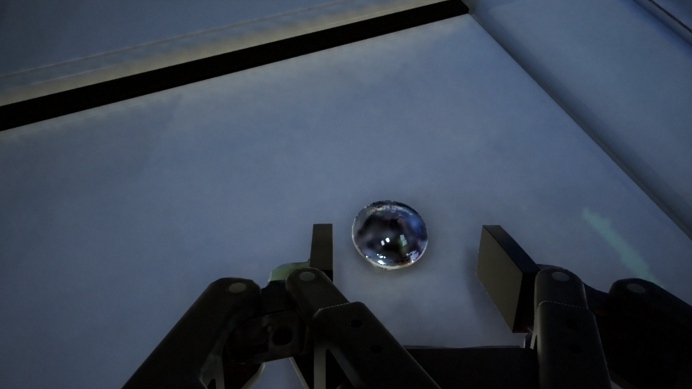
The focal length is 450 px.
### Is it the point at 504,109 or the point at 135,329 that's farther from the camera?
the point at 504,109

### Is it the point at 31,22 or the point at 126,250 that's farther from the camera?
the point at 31,22

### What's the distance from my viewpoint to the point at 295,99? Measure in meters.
around 0.254 meters

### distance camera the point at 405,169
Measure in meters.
around 0.229 meters

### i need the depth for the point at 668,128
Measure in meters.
around 0.220 meters

